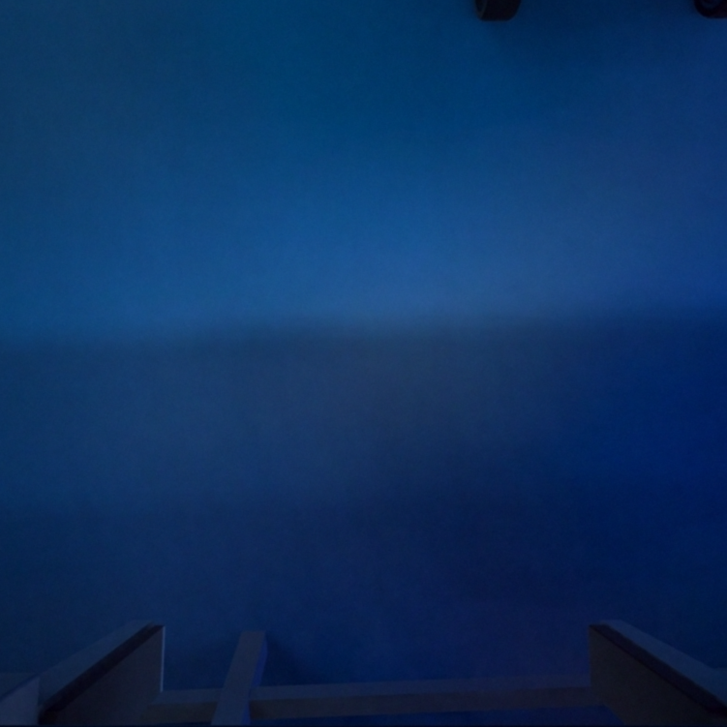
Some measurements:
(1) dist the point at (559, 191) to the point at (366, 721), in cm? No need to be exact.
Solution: The distance is about 93 cm.
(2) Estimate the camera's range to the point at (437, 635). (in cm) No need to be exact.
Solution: 108 cm or so.
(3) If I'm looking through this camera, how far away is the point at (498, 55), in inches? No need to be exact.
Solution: Maybe 38 in.
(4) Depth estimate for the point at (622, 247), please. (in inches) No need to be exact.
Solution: Its depth is about 39 in.
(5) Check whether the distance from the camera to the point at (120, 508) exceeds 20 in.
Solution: yes
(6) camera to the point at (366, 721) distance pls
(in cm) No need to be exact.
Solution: Somewhere near 110 cm.
